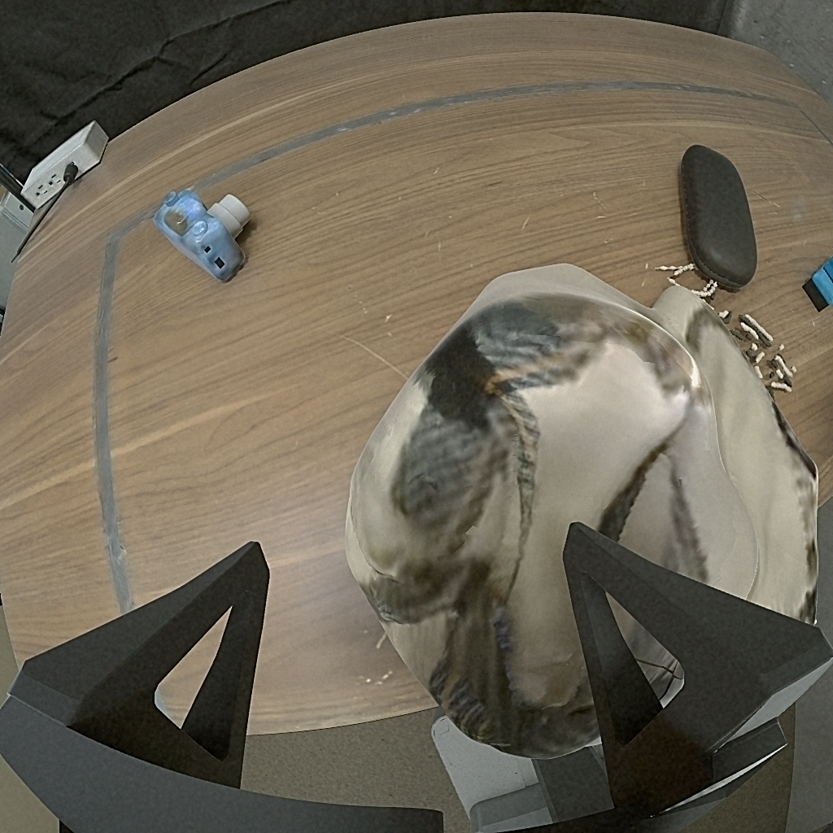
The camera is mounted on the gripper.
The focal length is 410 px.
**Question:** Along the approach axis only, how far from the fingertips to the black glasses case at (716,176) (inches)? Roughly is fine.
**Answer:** 9 in ahead.

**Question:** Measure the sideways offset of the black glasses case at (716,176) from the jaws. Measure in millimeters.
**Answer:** Best guess: 260 mm right.

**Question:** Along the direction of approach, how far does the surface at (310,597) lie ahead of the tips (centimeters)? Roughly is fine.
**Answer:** About 7 cm, forward only.

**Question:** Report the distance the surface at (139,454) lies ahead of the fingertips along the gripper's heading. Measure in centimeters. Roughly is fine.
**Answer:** About 13 cm, forward only.

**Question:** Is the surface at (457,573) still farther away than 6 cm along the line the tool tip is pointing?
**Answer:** no

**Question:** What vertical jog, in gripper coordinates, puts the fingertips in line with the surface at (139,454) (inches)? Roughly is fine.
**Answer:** Move 2 in down.

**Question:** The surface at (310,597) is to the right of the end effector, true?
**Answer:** no

